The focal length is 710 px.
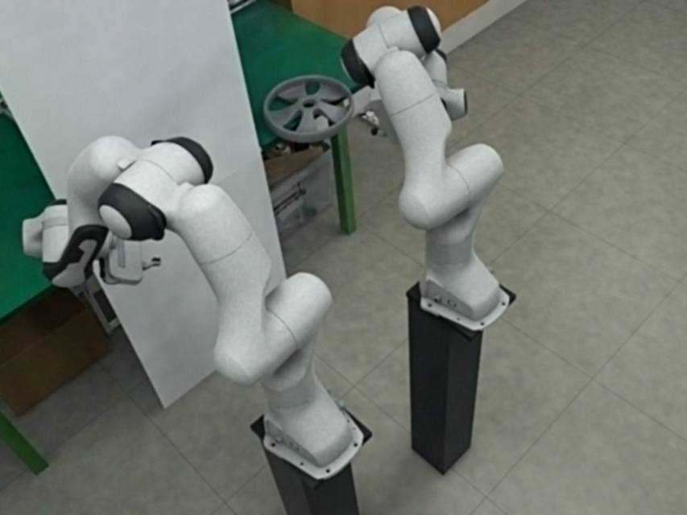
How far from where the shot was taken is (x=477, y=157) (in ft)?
4.863

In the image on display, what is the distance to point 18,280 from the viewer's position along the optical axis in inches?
75.44

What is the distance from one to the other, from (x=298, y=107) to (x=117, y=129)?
2.110 feet

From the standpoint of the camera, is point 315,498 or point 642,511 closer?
point 315,498

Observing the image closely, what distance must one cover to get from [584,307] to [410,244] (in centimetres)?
74.9

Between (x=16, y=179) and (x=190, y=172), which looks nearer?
(x=190, y=172)

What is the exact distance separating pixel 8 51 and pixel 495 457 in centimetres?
184.9

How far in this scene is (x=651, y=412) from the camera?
7.925 feet

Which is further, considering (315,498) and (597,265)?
(597,265)

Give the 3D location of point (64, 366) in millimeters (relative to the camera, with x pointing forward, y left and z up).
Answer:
(2641, 1042, -407)

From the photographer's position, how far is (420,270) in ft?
9.582

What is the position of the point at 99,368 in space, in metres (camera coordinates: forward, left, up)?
(2.726, 0.939, -0.429)

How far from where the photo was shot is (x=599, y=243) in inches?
115.71

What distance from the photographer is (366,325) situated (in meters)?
2.758

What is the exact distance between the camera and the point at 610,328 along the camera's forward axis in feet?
8.711

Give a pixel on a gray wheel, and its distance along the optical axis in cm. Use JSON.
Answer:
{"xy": [295, 96], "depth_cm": 231.1}

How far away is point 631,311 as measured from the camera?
8.852 feet

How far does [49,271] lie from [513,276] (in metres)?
1.925
